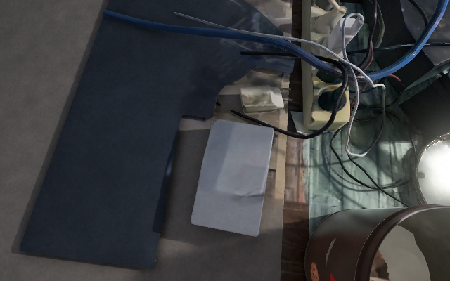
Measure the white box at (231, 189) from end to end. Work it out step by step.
Actual span ≈ 13.5 cm
Opposite edges: (223, 230), (245, 123)
Span in the image = √((245 - 223)² + (230 - 123)²) = 109 px
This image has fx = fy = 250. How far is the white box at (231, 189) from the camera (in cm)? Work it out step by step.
Depth = focal length · actual span / span in the image = 250 · 13.5 / 109 = 31.0 cm
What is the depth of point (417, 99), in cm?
36.5
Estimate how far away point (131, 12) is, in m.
0.422
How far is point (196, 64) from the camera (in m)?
0.388
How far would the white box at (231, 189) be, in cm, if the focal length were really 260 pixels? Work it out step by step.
Depth = focal length · actual span / span in the image = 260 · 13.5 / 109 = 32.2 cm
